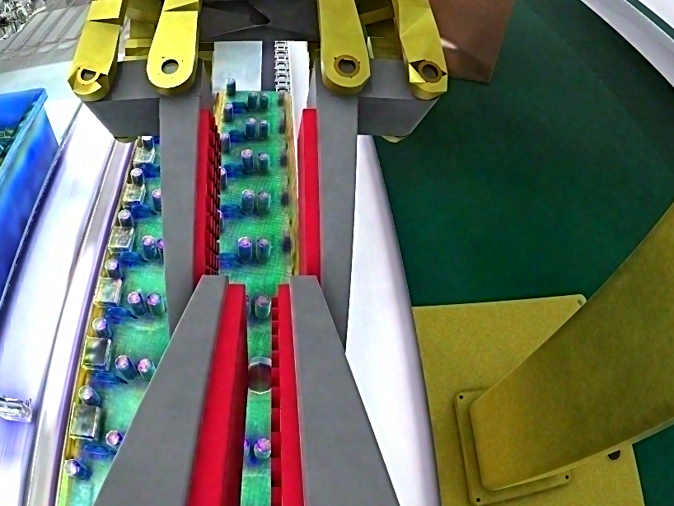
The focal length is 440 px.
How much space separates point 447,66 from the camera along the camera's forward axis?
5.644ft

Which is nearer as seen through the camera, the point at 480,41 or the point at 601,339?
the point at 601,339

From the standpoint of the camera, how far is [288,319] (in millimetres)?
65

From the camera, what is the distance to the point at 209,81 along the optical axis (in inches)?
4.58

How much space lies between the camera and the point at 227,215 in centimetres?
21.9

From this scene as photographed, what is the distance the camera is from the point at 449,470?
58.2 centimetres

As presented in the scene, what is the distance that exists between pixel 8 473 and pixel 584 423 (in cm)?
45.0

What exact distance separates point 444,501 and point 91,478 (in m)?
0.557

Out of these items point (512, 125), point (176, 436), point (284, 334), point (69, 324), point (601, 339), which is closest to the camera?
point (176, 436)

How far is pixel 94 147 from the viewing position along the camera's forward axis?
0.229 m

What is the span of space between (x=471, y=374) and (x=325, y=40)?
67.1 cm

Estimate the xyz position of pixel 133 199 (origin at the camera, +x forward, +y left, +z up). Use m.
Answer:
(0.209, 0.104, 0.027)

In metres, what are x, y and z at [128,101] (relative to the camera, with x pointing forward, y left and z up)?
(0.089, 0.047, 0.035)

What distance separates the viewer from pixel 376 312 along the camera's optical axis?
0.194 meters

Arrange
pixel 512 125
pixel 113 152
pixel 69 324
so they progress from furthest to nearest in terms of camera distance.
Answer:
pixel 512 125 > pixel 113 152 > pixel 69 324

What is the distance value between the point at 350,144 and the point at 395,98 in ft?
0.054

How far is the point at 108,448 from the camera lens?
5.42 inches

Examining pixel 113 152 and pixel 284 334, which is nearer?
pixel 284 334

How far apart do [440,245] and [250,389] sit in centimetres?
115.7

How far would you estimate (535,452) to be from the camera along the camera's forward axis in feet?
1.456

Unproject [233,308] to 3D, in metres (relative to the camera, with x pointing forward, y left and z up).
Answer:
(0.066, 0.016, -0.009)

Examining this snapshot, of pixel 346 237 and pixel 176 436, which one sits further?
pixel 346 237

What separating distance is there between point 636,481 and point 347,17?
84.5cm
